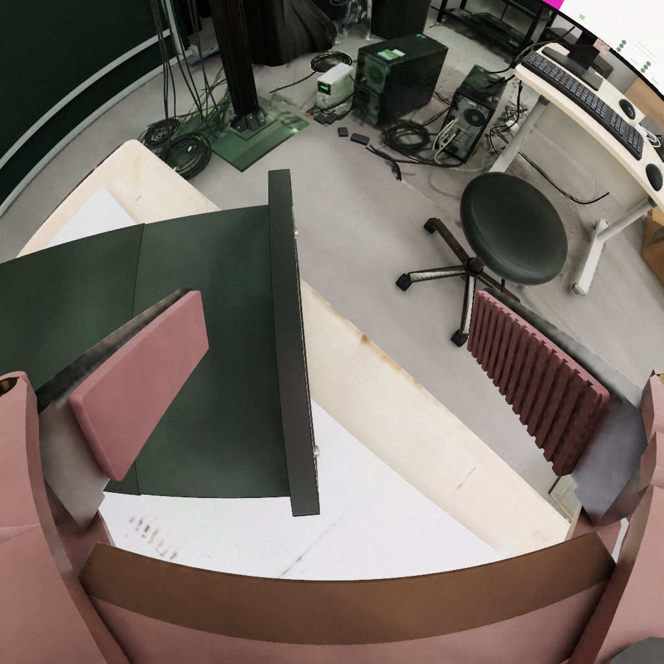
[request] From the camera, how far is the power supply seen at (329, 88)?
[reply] 1147 millimetres.
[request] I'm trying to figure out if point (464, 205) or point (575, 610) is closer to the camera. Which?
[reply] Point (575, 610).
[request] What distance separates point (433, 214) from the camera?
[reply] 1148 millimetres.
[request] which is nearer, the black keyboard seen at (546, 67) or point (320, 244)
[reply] The black keyboard seen at (546, 67).
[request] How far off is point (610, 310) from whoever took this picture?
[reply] 1104 millimetres.
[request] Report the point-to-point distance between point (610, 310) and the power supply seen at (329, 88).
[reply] 1595 millimetres.
